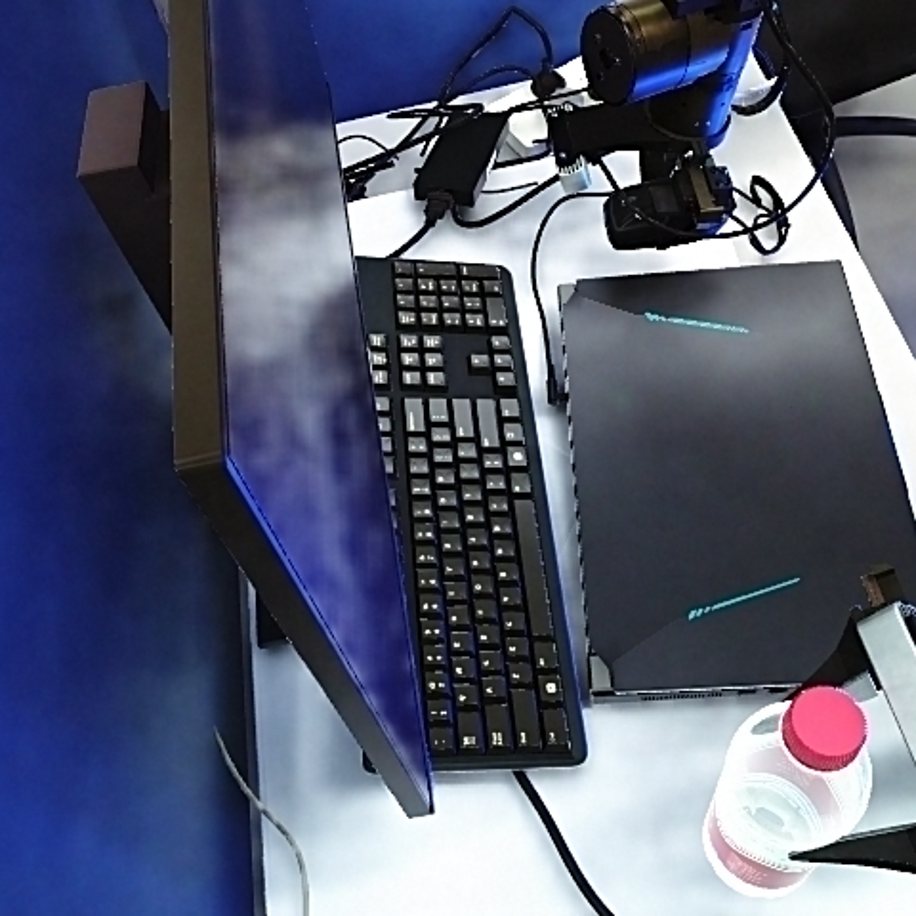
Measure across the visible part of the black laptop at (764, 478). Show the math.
Physical size ≈ 23.5 cm
Edge pixels: (574, 494), (902, 467)
Size in the image = √((902 - 574)² + (494 - 467)²) = 329 px
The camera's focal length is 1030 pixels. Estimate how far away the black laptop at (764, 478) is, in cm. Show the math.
Distance from the camera = focal length · physical size / size in the image = 1030 · 23.5 / 329 = 73.6 cm
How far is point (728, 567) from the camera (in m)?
0.71
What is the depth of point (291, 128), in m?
0.54
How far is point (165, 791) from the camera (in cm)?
60.5
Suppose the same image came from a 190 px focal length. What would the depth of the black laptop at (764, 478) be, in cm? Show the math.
Distance from the camera = focal length · physical size / size in the image = 190 · 23.5 / 329 = 13.6 cm
